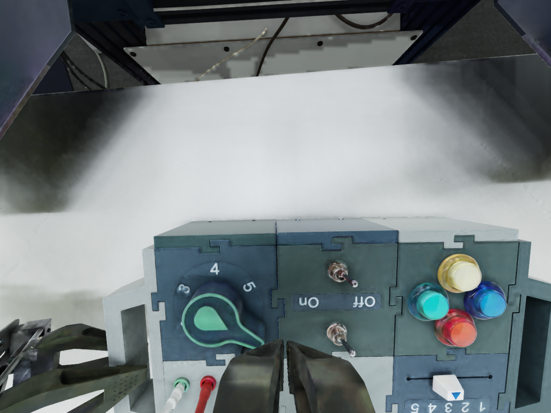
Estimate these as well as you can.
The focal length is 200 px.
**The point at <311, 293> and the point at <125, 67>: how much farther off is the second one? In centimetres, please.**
17.8 cm.

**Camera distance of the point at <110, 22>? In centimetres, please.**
25.7 cm.

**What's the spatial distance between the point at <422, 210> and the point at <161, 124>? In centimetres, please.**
32.5 cm.

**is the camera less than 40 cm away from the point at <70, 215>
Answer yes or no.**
Yes.

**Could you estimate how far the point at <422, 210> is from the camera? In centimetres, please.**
24.7 cm.

